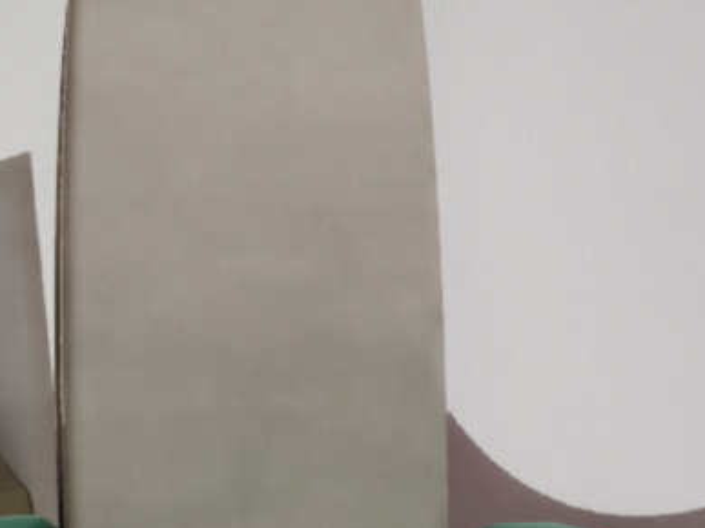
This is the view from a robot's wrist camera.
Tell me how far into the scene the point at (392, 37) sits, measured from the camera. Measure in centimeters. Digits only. 6.9
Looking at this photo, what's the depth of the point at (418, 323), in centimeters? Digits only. 6.5
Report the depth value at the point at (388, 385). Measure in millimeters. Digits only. 64
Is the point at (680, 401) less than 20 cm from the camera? yes
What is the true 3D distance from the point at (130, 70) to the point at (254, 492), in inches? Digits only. 0.9
